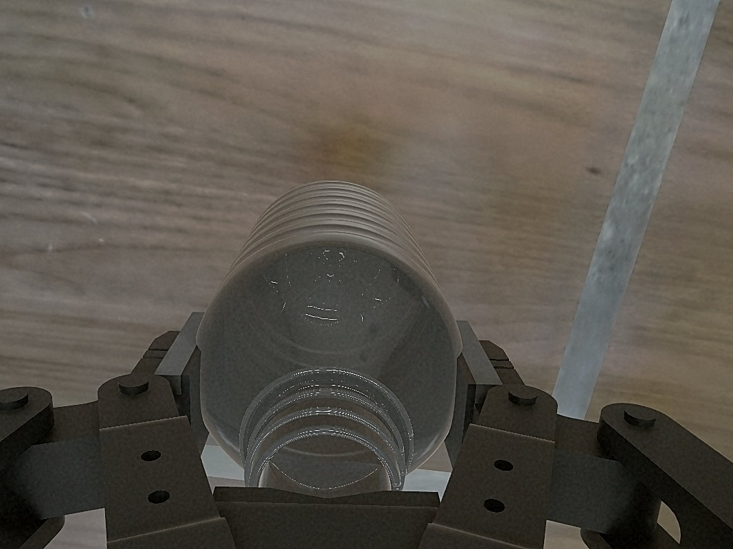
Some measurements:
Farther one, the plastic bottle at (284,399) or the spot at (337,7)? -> the spot at (337,7)
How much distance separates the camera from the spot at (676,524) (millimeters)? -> 327 millimeters
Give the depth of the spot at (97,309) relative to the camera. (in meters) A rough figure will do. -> 0.28 meters
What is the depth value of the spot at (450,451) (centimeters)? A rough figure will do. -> 13 centimeters
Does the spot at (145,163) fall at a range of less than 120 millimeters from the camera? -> no
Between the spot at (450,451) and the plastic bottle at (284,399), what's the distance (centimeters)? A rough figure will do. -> 5 centimeters
